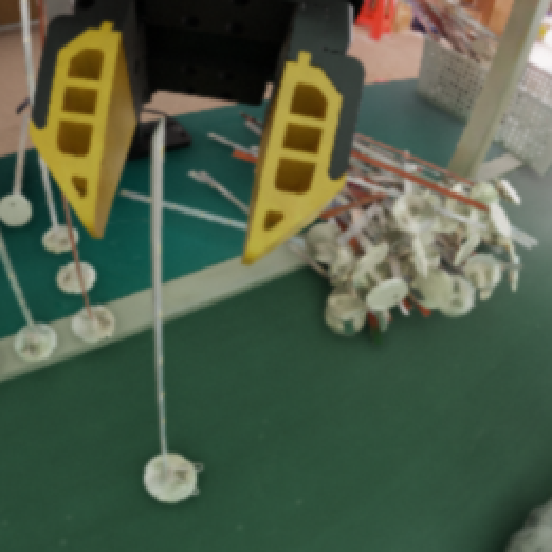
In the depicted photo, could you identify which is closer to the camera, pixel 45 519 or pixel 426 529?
pixel 45 519

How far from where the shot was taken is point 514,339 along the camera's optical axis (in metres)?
0.469

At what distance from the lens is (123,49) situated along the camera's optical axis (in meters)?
0.125

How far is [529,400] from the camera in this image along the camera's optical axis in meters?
0.415

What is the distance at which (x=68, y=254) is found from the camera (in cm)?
43.8

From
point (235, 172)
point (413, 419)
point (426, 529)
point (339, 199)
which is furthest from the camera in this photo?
point (235, 172)

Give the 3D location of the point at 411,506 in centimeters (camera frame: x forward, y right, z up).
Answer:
(33.3, 11.2, -19.3)

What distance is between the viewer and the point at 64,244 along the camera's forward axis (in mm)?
439

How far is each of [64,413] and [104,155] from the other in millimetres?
288

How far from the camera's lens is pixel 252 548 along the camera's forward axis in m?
0.296

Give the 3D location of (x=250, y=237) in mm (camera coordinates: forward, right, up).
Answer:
(134, -8, 11)

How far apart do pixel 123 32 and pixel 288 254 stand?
15.01 inches

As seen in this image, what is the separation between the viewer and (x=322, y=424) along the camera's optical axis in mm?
375

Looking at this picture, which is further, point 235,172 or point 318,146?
point 235,172

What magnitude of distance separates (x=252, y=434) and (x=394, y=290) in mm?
175

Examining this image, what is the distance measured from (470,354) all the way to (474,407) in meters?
0.064

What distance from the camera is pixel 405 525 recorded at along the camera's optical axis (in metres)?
0.321
